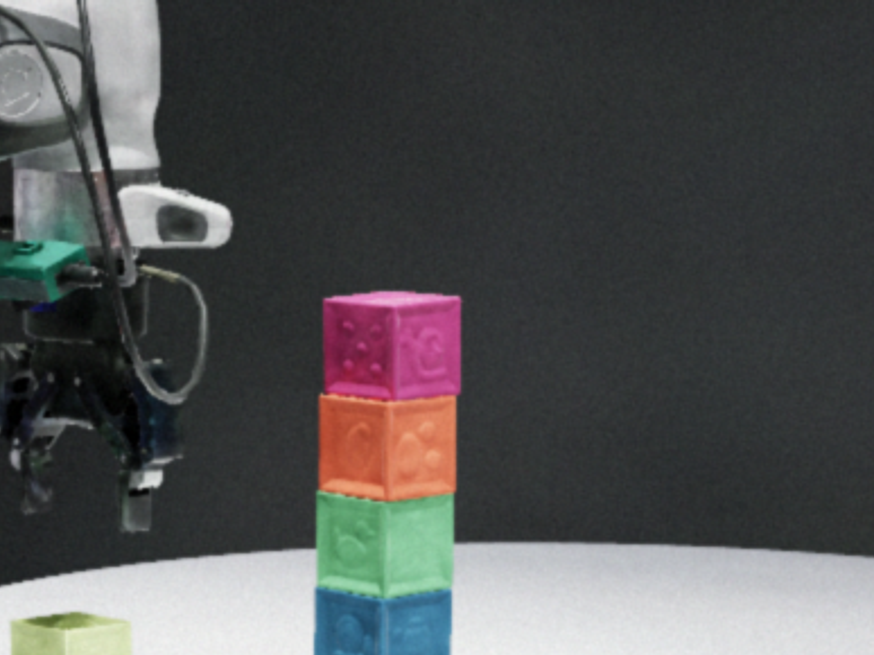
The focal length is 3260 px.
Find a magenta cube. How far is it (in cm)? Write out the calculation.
Location: (425, 333)
Edges: (322, 346), (460, 346)
Size in pixels = 460 − 322 = 138 px
True size ≈ 7.5 cm
Depth = focal length × true size / size in pixels = 3260 × 7.5 / 138 = 177.2 cm
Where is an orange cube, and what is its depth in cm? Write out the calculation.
Location: (396, 466)
Edges: (320, 446), (455, 449)
Size in pixels = √((455 − 320)² + (449 − 446)²) = 135 px
True size ≈ 7.4 cm
Depth = focal length × true size / size in pixels = 3260 × 7.4 / 135 = 178.7 cm
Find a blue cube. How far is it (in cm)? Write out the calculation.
Location: (416, 624)
Edges: (314, 640), (451, 640)
Size in pixels = 451 − 314 = 137 px
True size ≈ 7.6 cm
Depth = focal length × true size / size in pixels = 3260 × 7.6 / 137 = 180.8 cm
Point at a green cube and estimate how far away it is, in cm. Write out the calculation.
Location: (346, 549)
Edges: (316, 544), (453, 544)
Size in pixels = 453 − 316 = 137 px
True size ≈ 7.6 cm
Depth = focal length × true size / size in pixels = 3260 × 7.6 / 137 = 180.8 cm
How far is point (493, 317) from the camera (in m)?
2.98
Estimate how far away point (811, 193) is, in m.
2.76
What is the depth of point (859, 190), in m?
2.73
